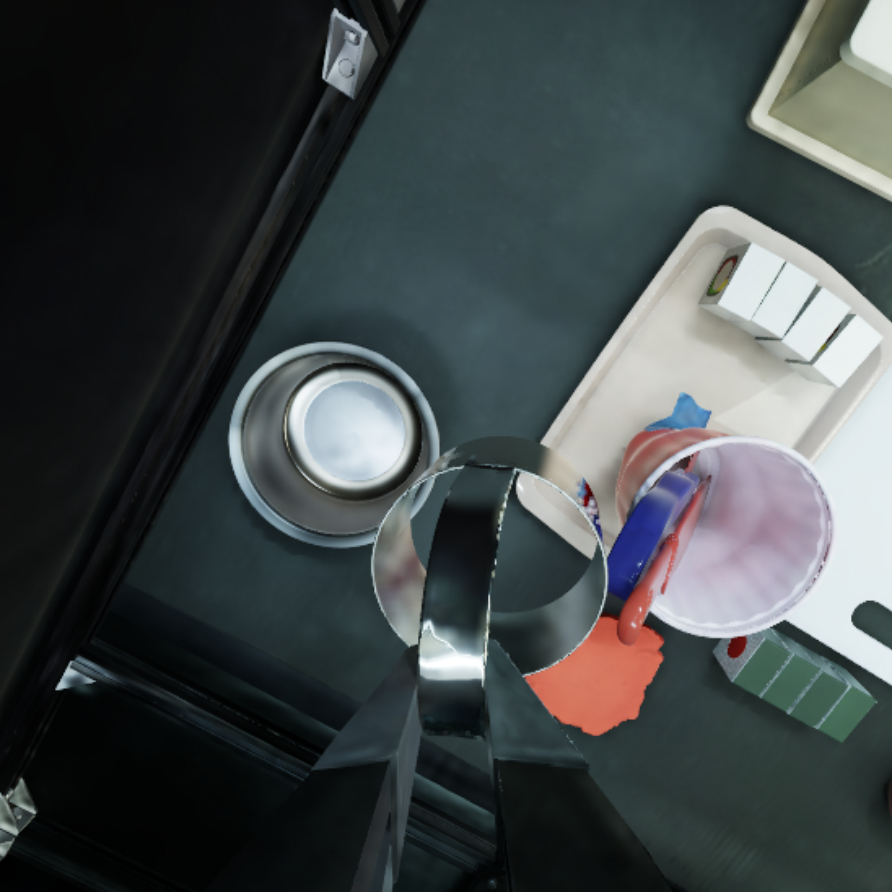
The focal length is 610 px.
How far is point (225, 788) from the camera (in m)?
0.455
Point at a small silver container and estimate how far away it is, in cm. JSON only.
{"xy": [448, 627], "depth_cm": 10.3}
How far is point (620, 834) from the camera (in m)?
0.075
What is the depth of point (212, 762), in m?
0.450
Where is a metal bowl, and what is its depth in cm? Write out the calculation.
Pixel: (327, 450)
Opposite edges: (265, 519), (388, 359)
Span in the image = √((388 − 265)² + (519 − 359)²) = 202 px
Actual span ≈ 11.9 cm
Depth = focal length × actual span ÷ span in the image = 610 × 11.9 ÷ 202 = 35.9 cm
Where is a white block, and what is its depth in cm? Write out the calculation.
Pixel: (814, 331)
Opposite edges: (777, 356), (829, 291)
Span in the image = √((829 − 777)² + (356 − 291)²) = 83 px
Actual span ≈ 4.8 cm
Depth = focal length × actual span ÷ span in the image = 610 × 4.8 ÷ 83 = 35.3 cm
